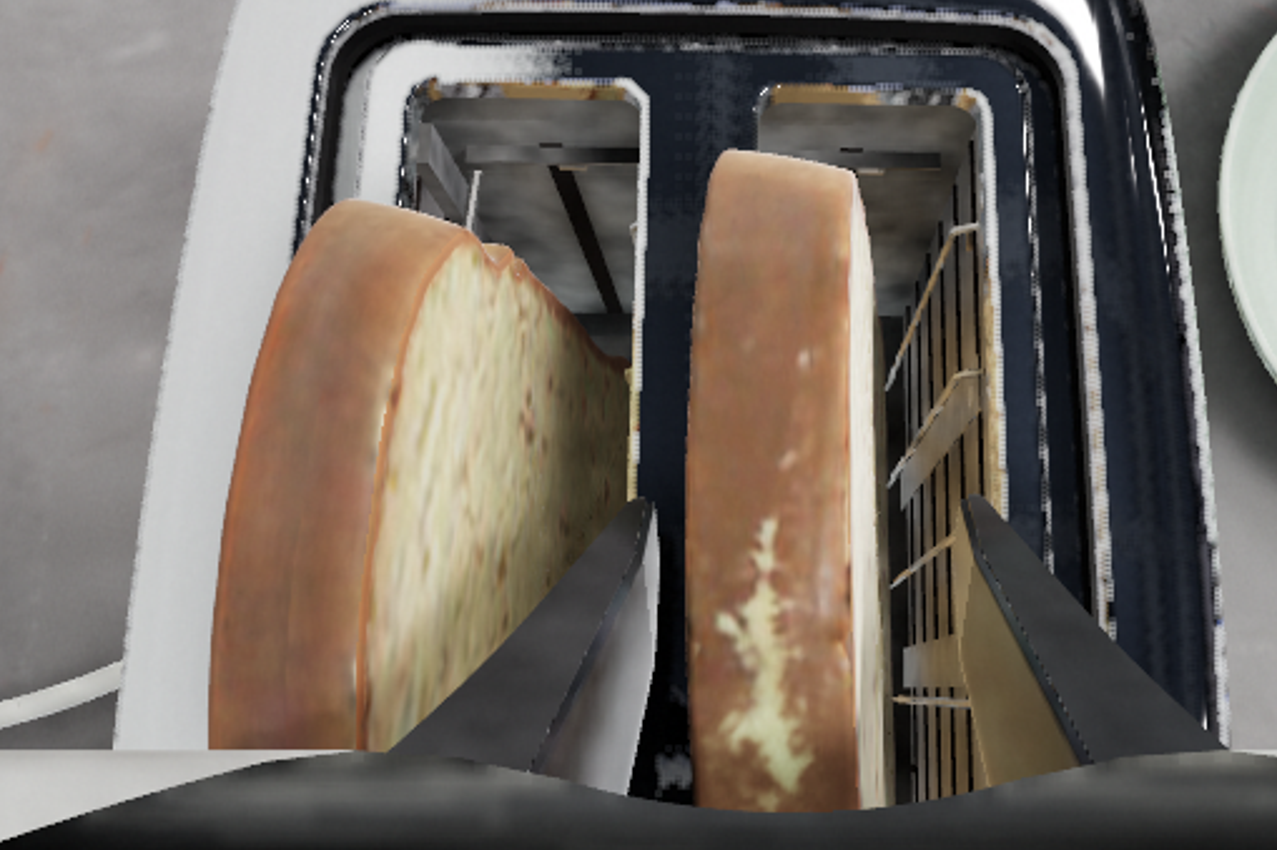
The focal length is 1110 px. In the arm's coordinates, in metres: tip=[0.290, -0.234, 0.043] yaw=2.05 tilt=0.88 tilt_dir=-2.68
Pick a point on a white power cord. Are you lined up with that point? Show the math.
White power cord: at (109, 675)
Where the gripper would land if lowered vertically: (791, 584)
Gap right in the picture: about -0.179 m
Gap up in the picture: about -0.017 m
Picture right, in the arm's axes = (cos(yaw), sin(yaw)) = (cos(2.05), sin(2.05)) = (-0.461, 0.887)
Picture up, in the arm's axes = (-sin(yaw), cos(yaw)) = (-0.887, -0.461)
Move = gap right * picture right + gap up * picture up = -0.179 * (-0.461, 0.887) + (-0.017) * (-0.887, -0.461) = (0.098, -0.151) m
New position = tip + move = (0.290, -0.234) + (0.098, -0.151) = (0.388, -0.385) m
Length of the move = sqrt(0.098^2 + (-0.151)^2) = 0.180 m
Lined up (within 0.02 m)? 0.180 >= 0.02, so no
